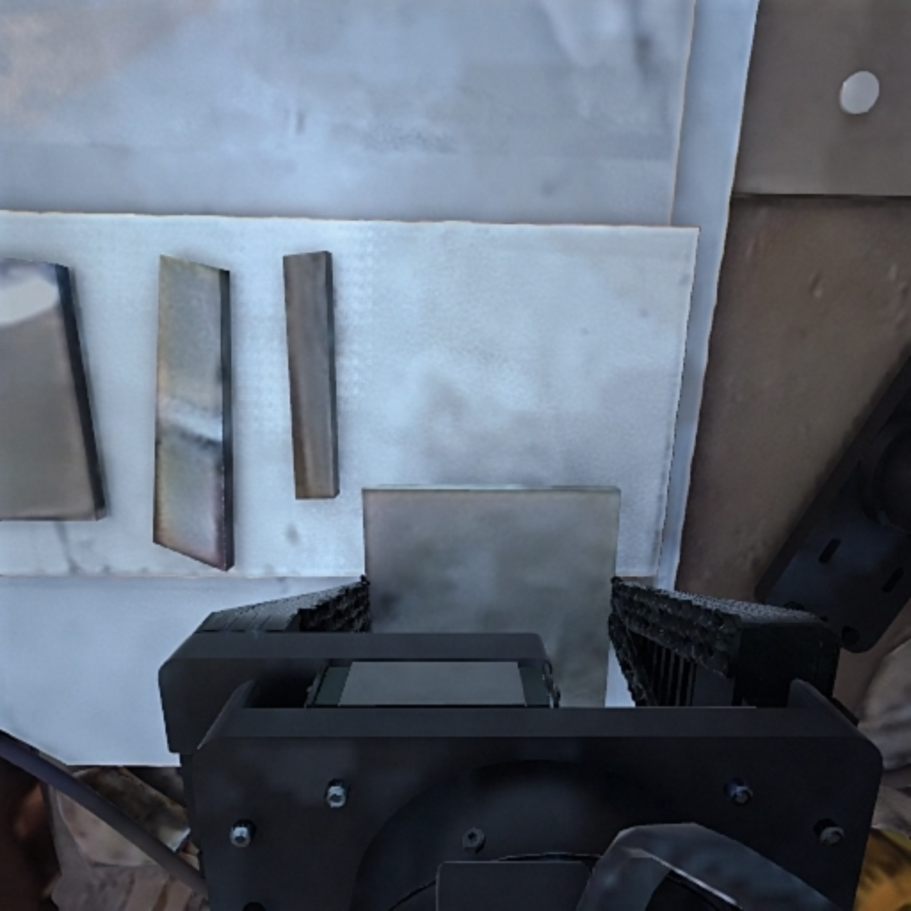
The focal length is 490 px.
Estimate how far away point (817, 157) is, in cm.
22.3
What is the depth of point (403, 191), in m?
0.210
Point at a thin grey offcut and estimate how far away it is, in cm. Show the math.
Position in the image: (315, 459)
Opposite edges: (307, 253), (315, 499)
Size in pixels = sqrt((315 - 307)^2 + (499 - 253)^2) = 246 px
Actual size: about 10.5 cm
Distance = focal length * actual size / size in pixels = 490 * 10.5 / 246 = 20.9 cm
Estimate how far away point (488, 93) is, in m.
0.202
